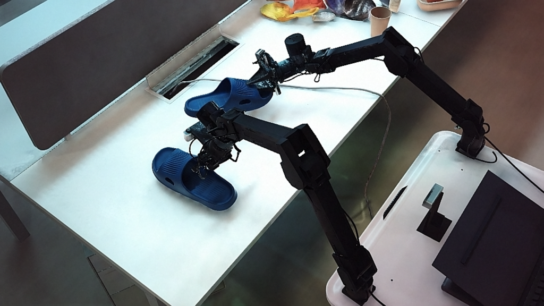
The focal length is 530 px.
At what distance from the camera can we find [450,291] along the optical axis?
4.119ft

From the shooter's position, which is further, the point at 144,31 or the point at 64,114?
the point at 144,31

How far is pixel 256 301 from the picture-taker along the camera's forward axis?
81.49 inches

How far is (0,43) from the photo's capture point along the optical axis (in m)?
1.994

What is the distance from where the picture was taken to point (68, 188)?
1520 millimetres

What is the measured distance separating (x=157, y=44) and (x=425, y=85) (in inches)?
35.16

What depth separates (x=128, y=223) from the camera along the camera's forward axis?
1.435 meters

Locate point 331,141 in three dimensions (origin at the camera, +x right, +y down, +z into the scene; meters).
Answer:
(0.183, -0.037, 1.614)

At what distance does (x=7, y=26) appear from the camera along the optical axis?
6.780ft

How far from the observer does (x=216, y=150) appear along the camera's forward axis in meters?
1.353

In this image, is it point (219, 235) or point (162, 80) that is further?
point (162, 80)

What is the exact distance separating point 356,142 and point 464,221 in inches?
52.11

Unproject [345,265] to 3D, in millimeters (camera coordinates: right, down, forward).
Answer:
(165, 255, 1188)

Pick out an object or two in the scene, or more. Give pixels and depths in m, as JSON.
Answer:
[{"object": "beige cable box lid", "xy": [186, 56], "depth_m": 1.877}]

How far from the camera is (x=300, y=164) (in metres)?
1.078

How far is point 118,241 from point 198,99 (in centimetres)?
50.0

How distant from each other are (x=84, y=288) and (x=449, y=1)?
1.828 metres

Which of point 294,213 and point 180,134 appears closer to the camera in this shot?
point 180,134
